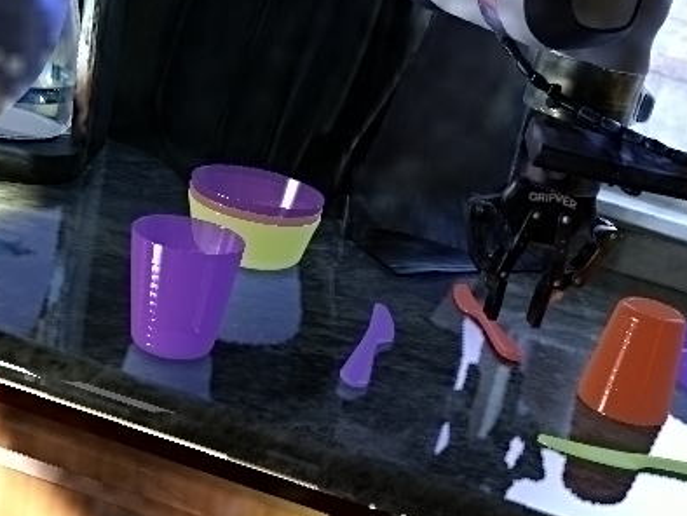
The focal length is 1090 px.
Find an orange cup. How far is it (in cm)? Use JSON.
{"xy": [651, 344], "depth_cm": 84.0}
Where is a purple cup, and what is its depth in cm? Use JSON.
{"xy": [190, 258], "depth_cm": 71.7}
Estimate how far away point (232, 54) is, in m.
1.189
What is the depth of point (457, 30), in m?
1.092
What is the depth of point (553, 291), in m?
0.927
